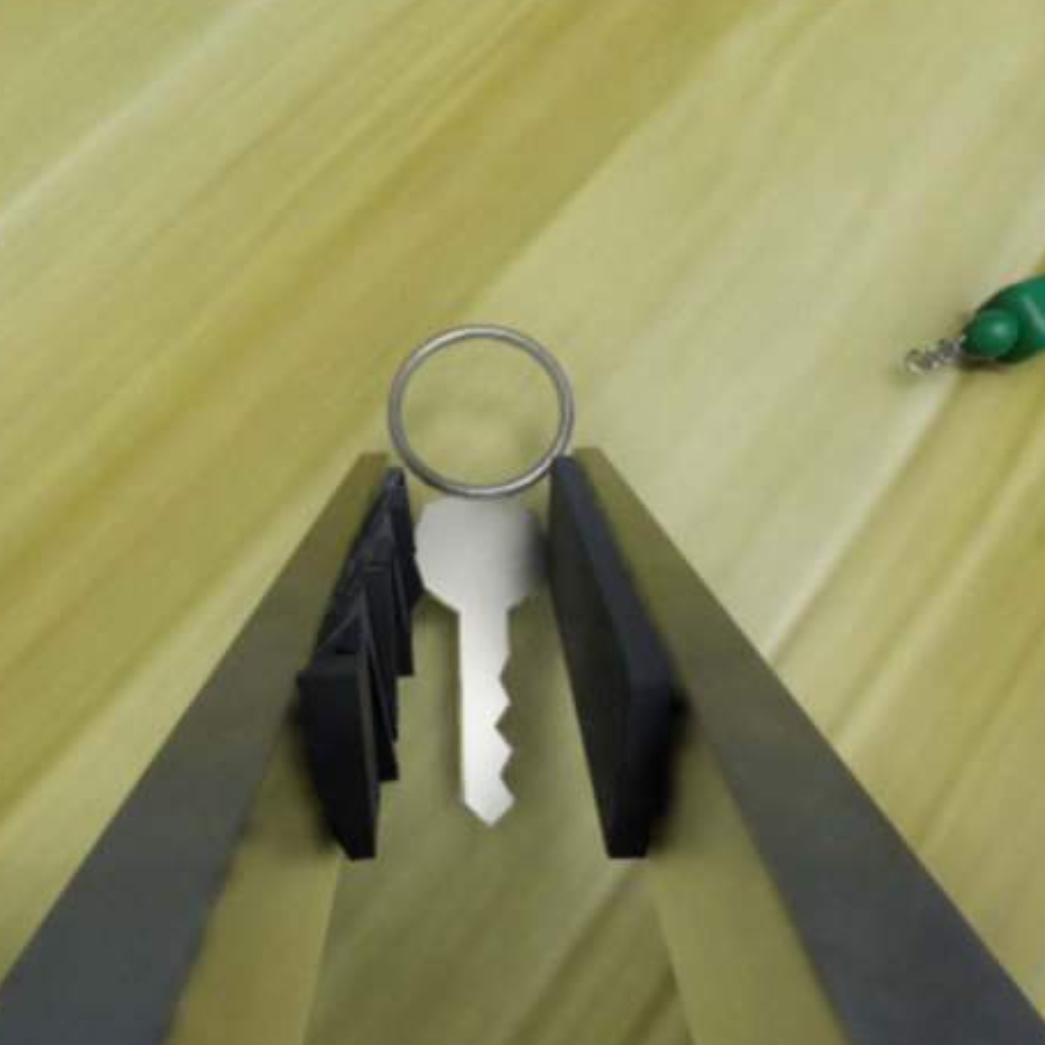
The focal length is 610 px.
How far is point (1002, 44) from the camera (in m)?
0.130
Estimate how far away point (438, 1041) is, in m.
0.087
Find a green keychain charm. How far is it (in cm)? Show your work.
Position in the image: (1041, 321)
Edges: (1004, 288), (1032, 358)
Size in pixels = √((1032 - 1004)² + (358 - 288)²) = 75 px
Physical size ≈ 1.3 cm
Distance from the camera = focal length × physical size / size in pixels = 610 × 1.3 / 75 = 10.6 cm
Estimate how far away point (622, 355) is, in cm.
11.3
